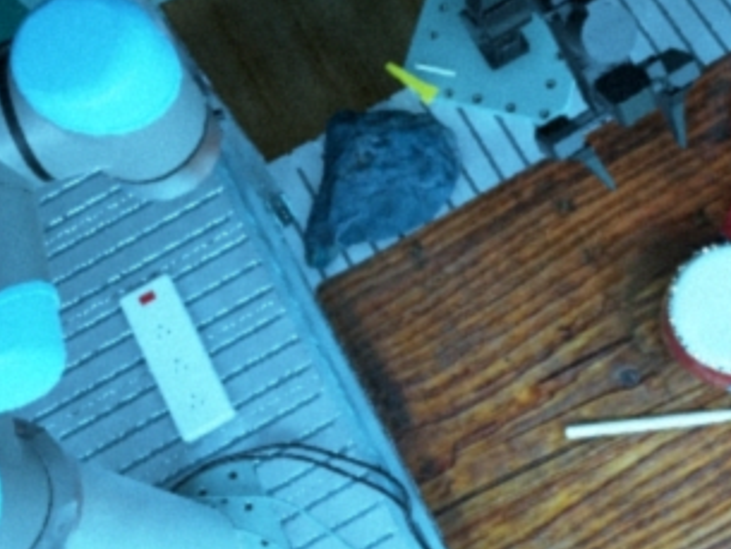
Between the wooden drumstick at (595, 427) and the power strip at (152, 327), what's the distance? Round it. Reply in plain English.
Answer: approx 0.6 m
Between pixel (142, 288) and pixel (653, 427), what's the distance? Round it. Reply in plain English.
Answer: approx 0.7 m
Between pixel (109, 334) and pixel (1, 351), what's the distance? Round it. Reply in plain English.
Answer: approx 1.1 m
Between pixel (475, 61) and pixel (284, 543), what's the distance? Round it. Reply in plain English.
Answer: approx 0.7 m
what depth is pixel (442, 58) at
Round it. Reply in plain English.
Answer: It's roughly 1.7 m from the lens.
